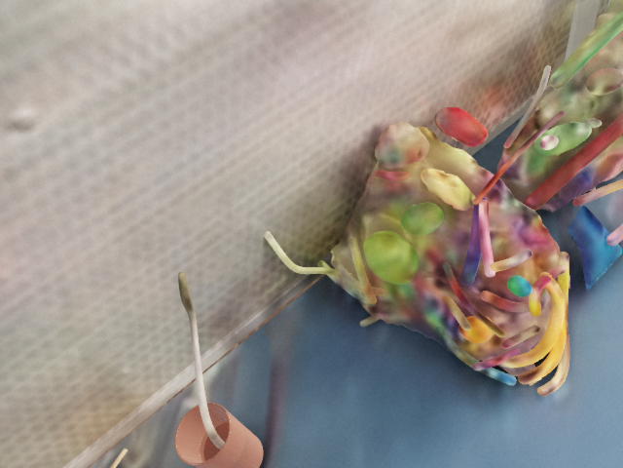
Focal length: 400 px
From this vantage point, how far off is the spot at 443,231?
Roughly 13.2 in
How far is the blue scrap at 593,268 from me, looking through this camera?
Roughly 12.8 in
Which object lies further away from the lens, the spot at 313,327 or the spot at 557,361?
The spot at 313,327
Between the blue scrap at 593,268 and the spot at 443,231, what's the distance?
Roughly 4.8 in
